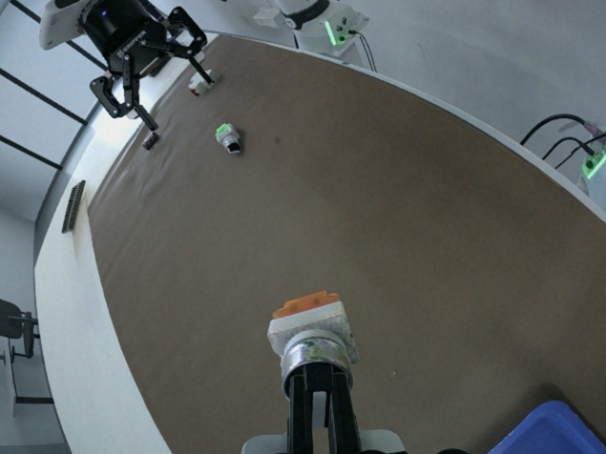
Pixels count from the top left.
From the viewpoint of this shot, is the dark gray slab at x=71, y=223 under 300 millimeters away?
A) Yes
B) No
B
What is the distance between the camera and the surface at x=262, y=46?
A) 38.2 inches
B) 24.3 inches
B
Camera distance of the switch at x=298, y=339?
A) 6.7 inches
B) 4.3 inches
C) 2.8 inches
B
